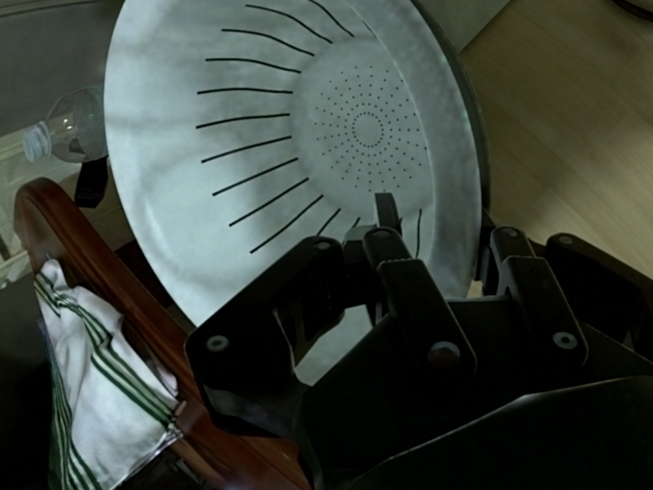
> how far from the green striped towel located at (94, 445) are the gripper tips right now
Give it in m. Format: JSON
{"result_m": 0.367}
